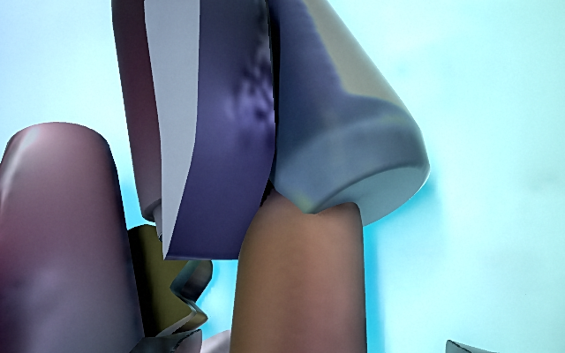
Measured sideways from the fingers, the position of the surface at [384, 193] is 2 cm right.
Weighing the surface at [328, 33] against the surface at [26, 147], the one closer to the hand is the surface at [328, 33].
